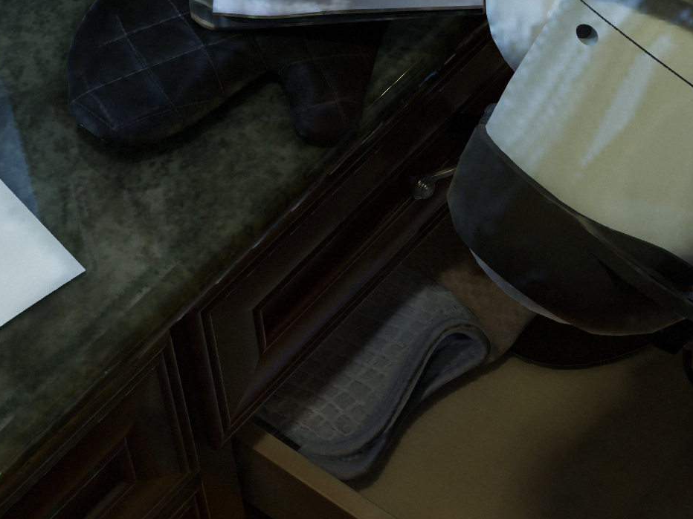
The depth of point (430, 16) is 114.0 cm.
From the viewpoint of this photo, point (592, 313) is 68.8 cm away.
The depth of point (149, 408) is 112.1 cm.
The range from the camera to point (271, 445) is 128.6 cm.
